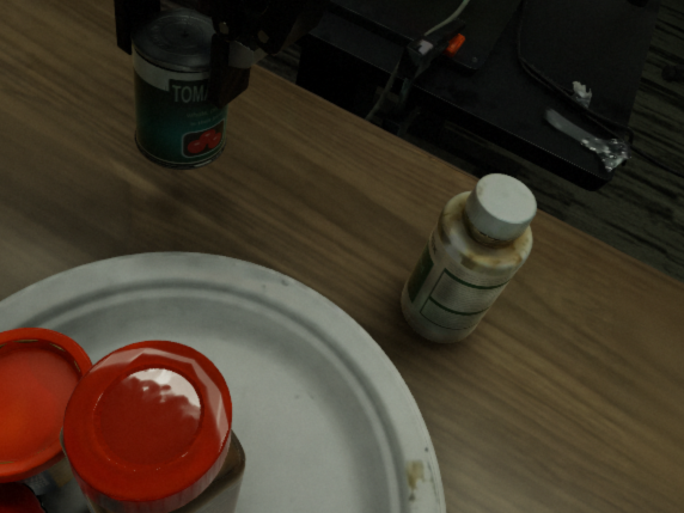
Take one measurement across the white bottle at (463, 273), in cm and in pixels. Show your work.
Real size ≈ 4.1 cm
Endpoints: (422, 250), (499, 294)
Apparent size = √((499 − 422)² + (294 − 250)²) = 89 px
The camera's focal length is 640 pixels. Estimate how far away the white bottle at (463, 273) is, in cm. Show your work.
Depth = focal length × real size ÷ apparent size = 640 × 4.1 ÷ 89 = 29.5 cm
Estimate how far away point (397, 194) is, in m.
0.383
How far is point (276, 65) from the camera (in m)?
2.087
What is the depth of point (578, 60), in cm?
68.9
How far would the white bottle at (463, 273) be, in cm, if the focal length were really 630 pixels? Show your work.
Depth = focal length × real size ÷ apparent size = 630 × 4.1 ÷ 89 = 29.0 cm
